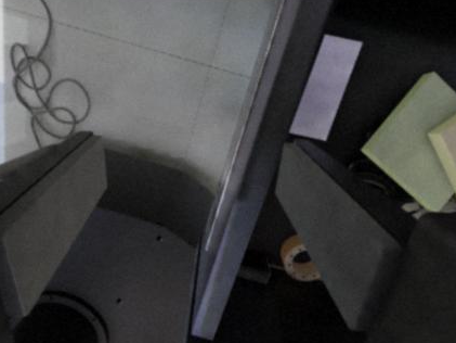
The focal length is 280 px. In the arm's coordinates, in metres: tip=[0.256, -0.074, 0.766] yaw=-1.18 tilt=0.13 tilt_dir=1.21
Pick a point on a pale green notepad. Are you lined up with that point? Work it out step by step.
Pale green notepad: at (401, 132)
Where the gripper would land: (217, 85)
Error right in the picture ≈ 0.145 m
Error up in the picture ≈ -0.009 m
Picture right, in the arm's axes = (cos(yaw), sin(yaw)) = (cos(-1.18), sin(-1.18)) = (0.381, -0.925)
Picture up, in the arm's axes = (-sin(yaw), cos(yaw)) = (0.925, 0.381)
Move = error right · picture right + error up · picture up = 0.145 · (0.381, -0.925) + (-0.009) · (0.925, 0.381) = (0.047, -0.138) m
Goal = tip + move = (0.256, -0.074) + (0.047, -0.138) = (0.303, -0.212) m
Length of the move = √(0.047² + (-0.138)²) = 0.146 m
Lined up (within 0.02 m)? 0.146 ≥ 0.02, so no
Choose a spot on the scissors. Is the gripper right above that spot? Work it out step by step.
Scissors: at (386, 188)
Where the gripper would land: (217, 85)
Error right in the picture ≈ 0.150 m
Error up in the picture ≈ -0.056 m
Picture right, in the arm's axes = (cos(yaw), sin(yaw)) = (cos(-1.18), sin(-1.18)) = (0.381, -0.925)
Picture up, in the arm's axes = (-sin(yaw), cos(yaw)) = (0.925, 0.381)
Move = error right · picture right + error up · picture up = 0.150 · (0.381, -0.925) + (-0.056) · (0.925, 0.381) = (0.005, -0.160) m
Goal = tip + move = (0.256, -0.074) + (0.005, -0.160) = (0.261, -0.234) m
Length of the move = √(0.005² + (-0.160)²) = 0.160 m
Lined up (within 0.02 m)? 0.160 ≥ 0.02, so no
